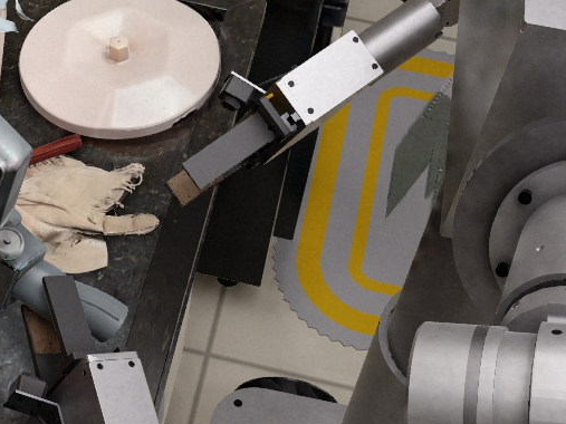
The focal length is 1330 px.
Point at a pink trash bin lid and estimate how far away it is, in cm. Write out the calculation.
Position in the image: (109, 61)
Opposite edges: (18, 69), (221, 69)
Size in pixels = 221 − 18 = 203 px
Physical size ≈ 22.2 cm
Distance from the camera = focal length × physical size / size in pixels = 1330 × 22.2 / 203 = 145.4 cm
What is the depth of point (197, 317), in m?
2.335
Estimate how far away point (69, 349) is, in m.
1.024
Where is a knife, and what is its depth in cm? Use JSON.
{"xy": [45, 153], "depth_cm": 139.9}
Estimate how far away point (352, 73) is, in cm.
107.6
